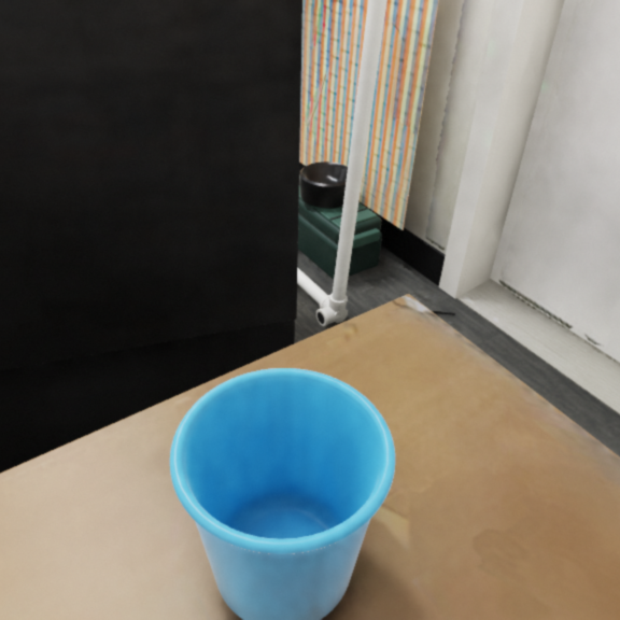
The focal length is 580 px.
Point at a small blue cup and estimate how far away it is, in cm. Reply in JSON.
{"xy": [251, 463], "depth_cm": 24.8}
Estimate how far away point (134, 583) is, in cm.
23.8
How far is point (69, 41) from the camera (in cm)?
49.3
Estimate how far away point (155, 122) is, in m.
0.555
